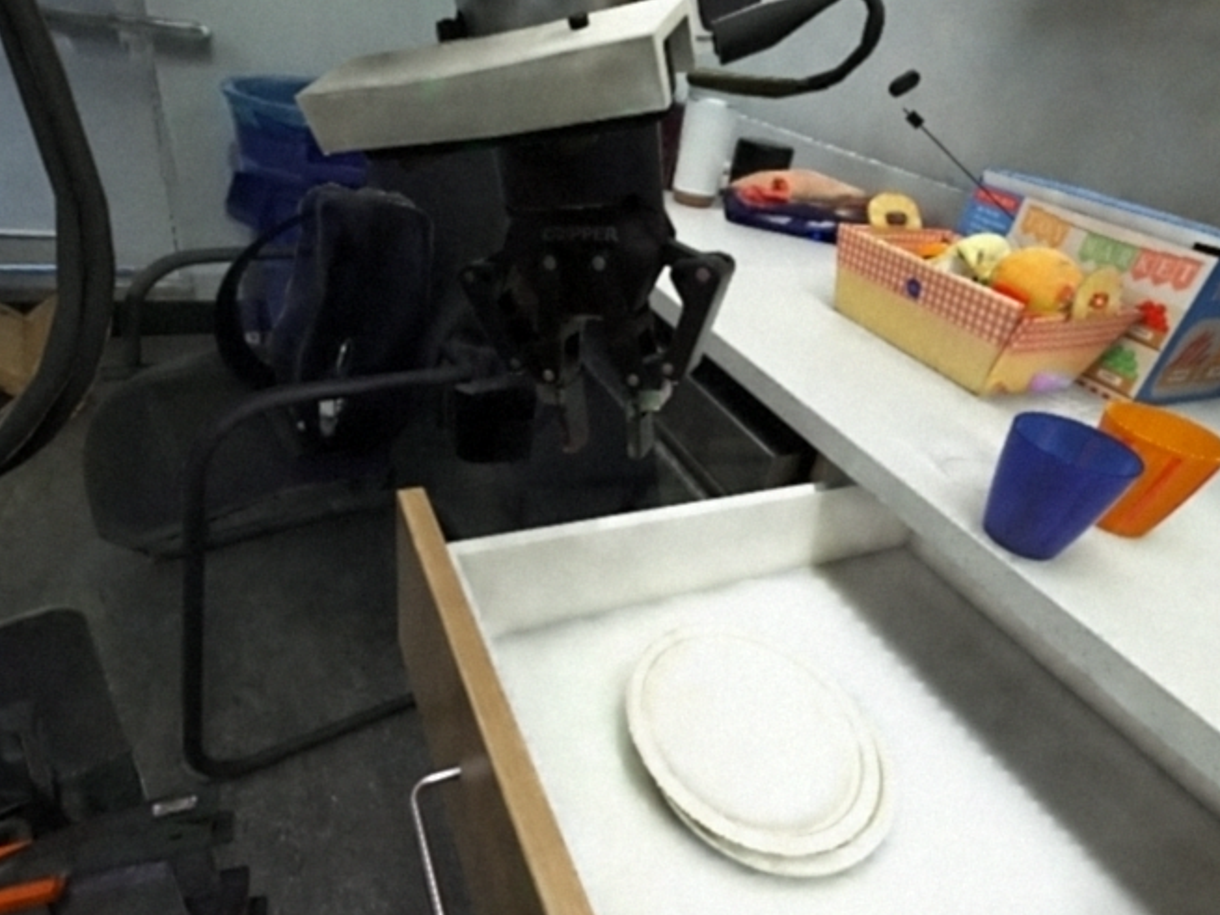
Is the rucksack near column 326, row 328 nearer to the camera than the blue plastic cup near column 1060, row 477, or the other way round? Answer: It's the blue plastic cup.
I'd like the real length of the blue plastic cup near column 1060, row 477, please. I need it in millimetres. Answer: I'd put the blue plastic cup near column 1060, row 477 at 100 mm.
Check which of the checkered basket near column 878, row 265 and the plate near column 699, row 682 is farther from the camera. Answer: The checkered basket is further.
